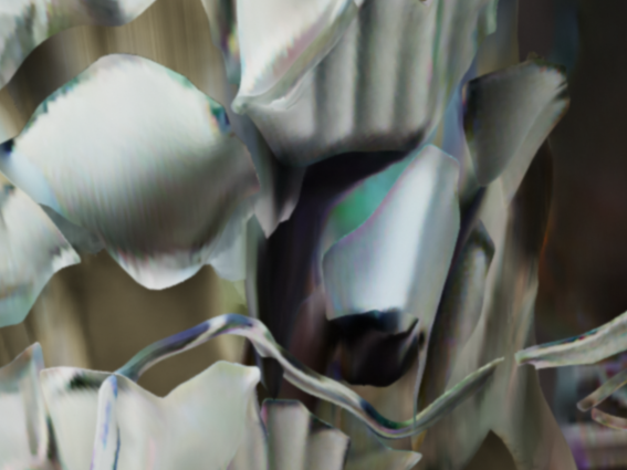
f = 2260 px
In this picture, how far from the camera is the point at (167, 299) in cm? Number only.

109.4

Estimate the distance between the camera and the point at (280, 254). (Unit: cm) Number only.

112.7

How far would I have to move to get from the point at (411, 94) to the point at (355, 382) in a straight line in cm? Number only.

15.1

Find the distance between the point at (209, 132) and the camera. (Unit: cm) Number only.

106.9

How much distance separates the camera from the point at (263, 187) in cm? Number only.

109.6

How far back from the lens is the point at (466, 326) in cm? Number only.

120.9

